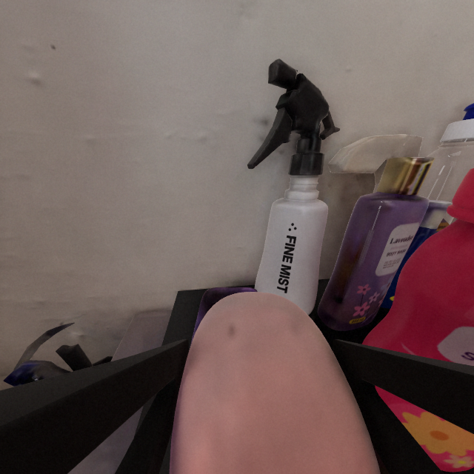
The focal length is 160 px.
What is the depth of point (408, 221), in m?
0.134
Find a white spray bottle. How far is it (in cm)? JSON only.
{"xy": [300, 208], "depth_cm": 15.3}
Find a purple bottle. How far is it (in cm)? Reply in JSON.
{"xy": [374, 243], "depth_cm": 13.9}
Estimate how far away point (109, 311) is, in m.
0.241
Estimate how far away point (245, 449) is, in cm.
4.1
